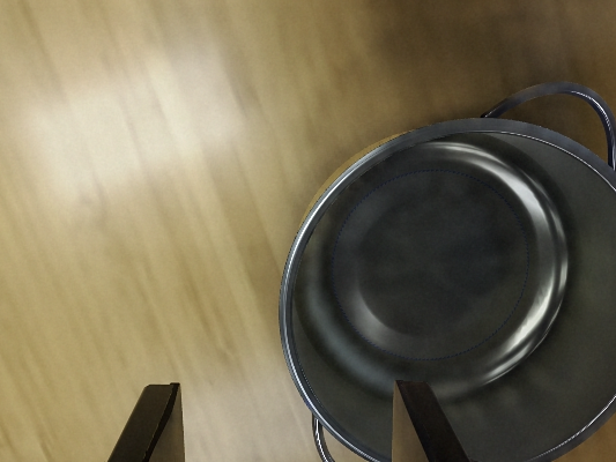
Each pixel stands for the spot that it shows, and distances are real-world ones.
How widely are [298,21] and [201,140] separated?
0.058 m

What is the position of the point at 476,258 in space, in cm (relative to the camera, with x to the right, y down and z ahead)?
(6.8, 1.1, 24.3)

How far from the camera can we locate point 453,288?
0.805 ft

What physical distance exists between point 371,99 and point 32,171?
0.446ft

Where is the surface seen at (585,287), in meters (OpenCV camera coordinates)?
(0.106, 0.021, 0.232)

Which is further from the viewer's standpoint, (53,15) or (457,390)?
(457,390)

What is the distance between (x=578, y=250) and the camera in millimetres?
235

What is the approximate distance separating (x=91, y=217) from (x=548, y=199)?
0.180 meters

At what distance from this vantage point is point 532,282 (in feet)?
0.806

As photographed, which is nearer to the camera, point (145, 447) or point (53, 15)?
point (145, 447)

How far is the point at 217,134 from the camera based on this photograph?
0.231m

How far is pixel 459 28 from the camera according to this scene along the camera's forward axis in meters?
0.226

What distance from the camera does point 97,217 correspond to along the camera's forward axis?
0.774 ft

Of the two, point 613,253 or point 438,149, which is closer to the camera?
point 613,253

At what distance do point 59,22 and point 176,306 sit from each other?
11.9 cm

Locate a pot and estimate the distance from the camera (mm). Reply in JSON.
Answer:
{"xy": [476, 238], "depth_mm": 241}

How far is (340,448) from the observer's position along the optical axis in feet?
0.854

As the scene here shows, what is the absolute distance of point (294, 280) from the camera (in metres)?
0.186
